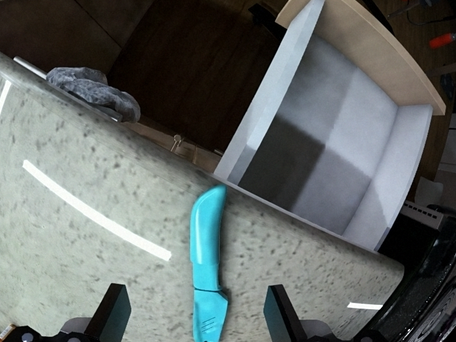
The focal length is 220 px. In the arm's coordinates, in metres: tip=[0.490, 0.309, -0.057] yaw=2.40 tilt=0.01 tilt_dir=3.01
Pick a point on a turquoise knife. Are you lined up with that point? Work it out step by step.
Turquoise knife: pixel (210, 246)
Where the gripper would land: (196, 252)
Error right in the picture ≈ 0.009 m
Error up in the picture ≈ 0.005 m
Picture right, in the arm's axes = (cos(yaw), sin(yaw)) = (cos(2.40), sin(2.40)) = (-0.737, 0.675)
Picture up, in the arm's axes = (-sin(yaw), cos(yaw)) = (-0.675, -0.737)
Move = error right · picture right + error up · picture up = 0.009 · (-0.737, 0.675) + 0.005 · (-0.675, -0.737) = (-0.010, 0.002) m
Goal = tip + move = (0.490, 0.309) + (-0.010, 0.002) = (0.480, 0.311) m
Length of the move = √((-0.010)² + 0.002²) = 0.010 m
Lined up (within 0.02 m)? 0.010 < 0.02, so yes
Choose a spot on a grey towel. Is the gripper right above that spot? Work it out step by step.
Grey towel: pixel (93, 91)
Where the gripper would land: (196, 252)
Error right in the picture ≈ -0.113 m
Error up in the picture ≈ 0.127 m
Picture right, in the arm's axes = (cos(yaw), sin(yaw)) = (cos(2.40), sin(2.40)) = (-0.737, 0.675)
Picture up, in the arm's axes = (-sin(yaw), cos(yaw)) = (-0.675, -0.737)
Move = error right · picture right + error up · picture up = -0.113 · (-0.737, 0.675) + 0.127 · (-0.675, -0.737) = (-0.002, -0.170) m
Goal = tip + move = (0.490, 0.309) + (-0.002, -0.170) = (0.488, 0.139) m
Length of the move = √((-0.002)² + (-0.170)²) = 0.170 m
Lined up (within 0.02 m)? 0.170 ≥ 0.02, so no
